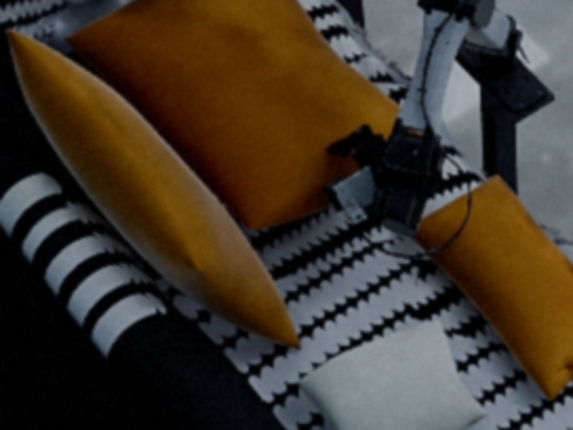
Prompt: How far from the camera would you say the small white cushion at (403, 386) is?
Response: about 4.41 meters

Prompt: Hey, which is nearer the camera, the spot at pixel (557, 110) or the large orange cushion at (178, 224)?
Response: the large orange cushion at (178, 224)

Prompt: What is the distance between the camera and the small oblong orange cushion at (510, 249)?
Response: about 4.51 meters

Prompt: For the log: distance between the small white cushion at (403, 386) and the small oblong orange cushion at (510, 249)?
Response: about 0.29 meters

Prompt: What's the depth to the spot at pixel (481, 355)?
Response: about 4.53 meters

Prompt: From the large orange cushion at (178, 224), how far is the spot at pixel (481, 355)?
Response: about 0.56 meters

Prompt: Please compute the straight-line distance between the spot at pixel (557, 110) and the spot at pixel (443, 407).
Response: about 1.04 meters

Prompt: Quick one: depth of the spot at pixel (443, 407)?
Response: about 4.39 meters

